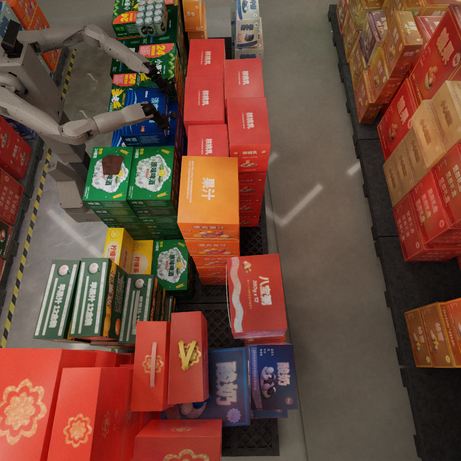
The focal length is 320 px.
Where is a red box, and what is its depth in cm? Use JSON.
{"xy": [241, 122], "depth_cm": 194.4}
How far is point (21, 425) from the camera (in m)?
1.06
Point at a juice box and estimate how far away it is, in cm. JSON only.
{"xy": [146, 287], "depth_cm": 183.1}
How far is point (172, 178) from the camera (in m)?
2.06
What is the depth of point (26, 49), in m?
1.72
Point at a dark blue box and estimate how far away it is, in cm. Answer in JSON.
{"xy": [273, 357], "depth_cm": 170.8}
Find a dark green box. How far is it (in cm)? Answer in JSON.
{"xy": [174, 18], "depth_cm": 243.3}
